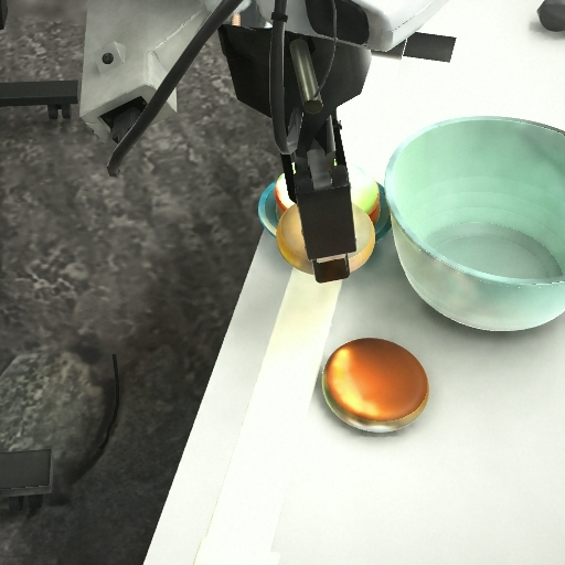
- Does the orange disc fit in 2 inches of space side to side? Answer yes or no.
= no
